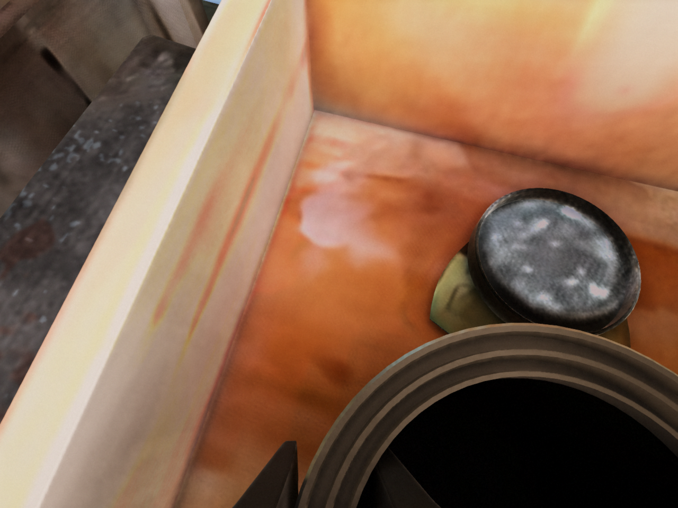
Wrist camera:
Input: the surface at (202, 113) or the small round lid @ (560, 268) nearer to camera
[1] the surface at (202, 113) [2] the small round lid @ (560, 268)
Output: [1]
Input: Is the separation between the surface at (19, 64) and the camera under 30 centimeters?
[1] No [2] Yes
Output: [1]
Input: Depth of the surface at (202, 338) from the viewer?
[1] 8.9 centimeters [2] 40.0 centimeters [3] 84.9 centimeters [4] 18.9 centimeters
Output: [4]
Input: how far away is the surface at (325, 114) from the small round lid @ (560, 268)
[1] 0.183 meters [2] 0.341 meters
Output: [1]
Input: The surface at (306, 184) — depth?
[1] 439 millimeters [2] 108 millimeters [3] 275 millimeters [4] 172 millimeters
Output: [3]
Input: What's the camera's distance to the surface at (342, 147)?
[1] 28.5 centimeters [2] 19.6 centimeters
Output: [1]
